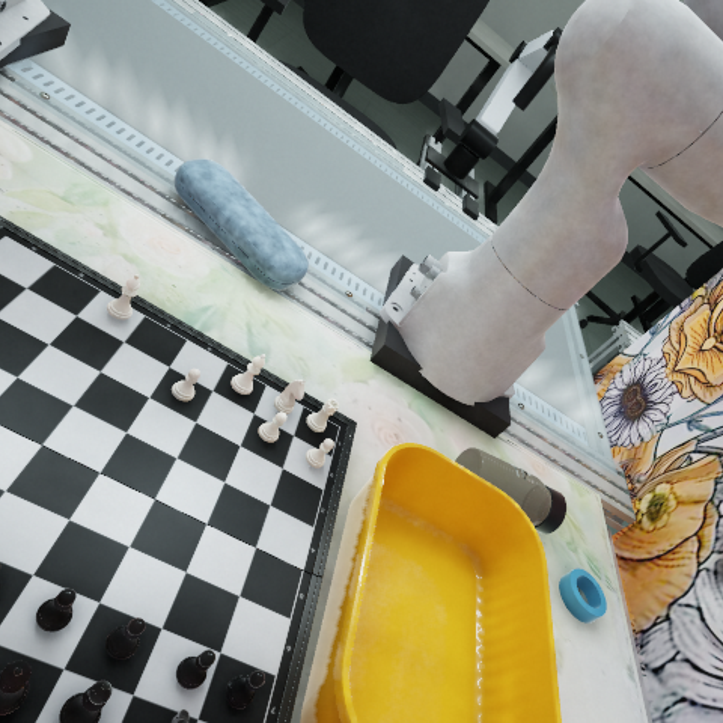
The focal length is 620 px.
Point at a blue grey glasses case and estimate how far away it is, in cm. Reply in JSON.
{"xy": [265, 250], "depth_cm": 60.3}
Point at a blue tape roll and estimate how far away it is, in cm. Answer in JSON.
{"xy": [597, 609], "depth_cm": 58.4}
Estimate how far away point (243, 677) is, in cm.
34.0
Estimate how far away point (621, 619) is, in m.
0.62
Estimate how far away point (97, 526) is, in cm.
35.1
